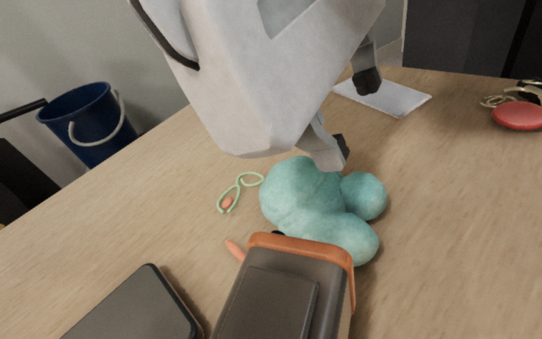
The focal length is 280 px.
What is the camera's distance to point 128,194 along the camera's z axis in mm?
325

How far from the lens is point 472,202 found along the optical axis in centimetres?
21.9

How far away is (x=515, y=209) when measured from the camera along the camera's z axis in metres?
0.207

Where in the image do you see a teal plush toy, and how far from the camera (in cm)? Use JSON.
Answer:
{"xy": [338, 221], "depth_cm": 19.5}

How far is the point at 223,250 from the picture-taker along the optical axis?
0.786ft

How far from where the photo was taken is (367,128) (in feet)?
1.023

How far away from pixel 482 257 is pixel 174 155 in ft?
1.068

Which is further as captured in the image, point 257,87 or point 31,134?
point 31,134

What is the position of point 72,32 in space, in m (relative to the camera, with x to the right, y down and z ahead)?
(-0.789, -0.543, 1.115)

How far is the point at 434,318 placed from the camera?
170 mm

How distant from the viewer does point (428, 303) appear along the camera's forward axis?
176 millimetres

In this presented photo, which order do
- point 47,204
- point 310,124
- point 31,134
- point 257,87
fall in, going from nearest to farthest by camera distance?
point 257,87, point 310,124, point 47,204, point 31,134

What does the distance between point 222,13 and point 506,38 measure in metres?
0.685

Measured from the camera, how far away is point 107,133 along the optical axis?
1.064m

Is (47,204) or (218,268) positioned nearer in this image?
(218,268)

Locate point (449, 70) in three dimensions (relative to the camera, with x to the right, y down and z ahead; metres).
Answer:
(0.352, -0.195, 0.555)

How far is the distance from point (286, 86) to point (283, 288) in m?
0.087

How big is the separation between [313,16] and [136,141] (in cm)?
34.8
